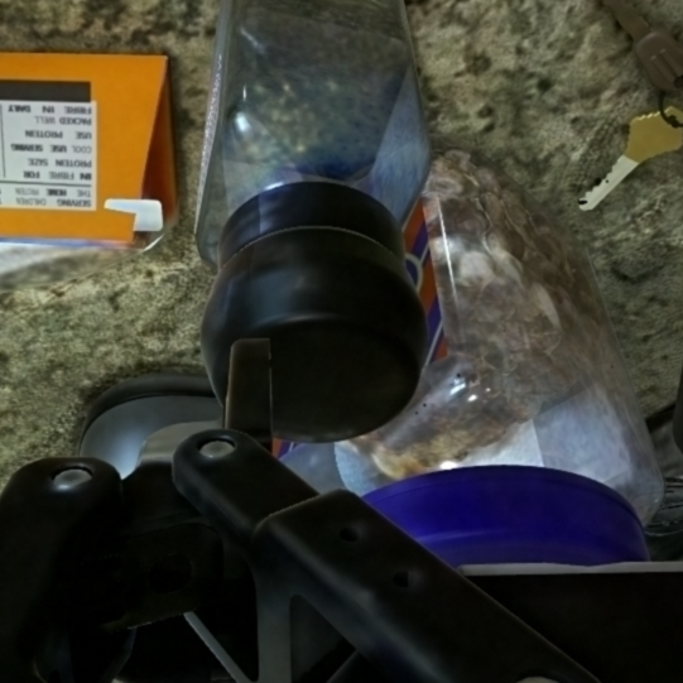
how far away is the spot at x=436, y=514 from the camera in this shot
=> Estimated at 256 millimetres.
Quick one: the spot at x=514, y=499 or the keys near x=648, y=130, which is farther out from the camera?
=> My answer is the keys near x=648, y=130.
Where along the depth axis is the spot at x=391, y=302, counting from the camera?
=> Maybe 186 millimetres.
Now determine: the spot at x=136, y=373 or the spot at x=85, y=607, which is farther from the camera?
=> The spot at x=136, y=373 is further.
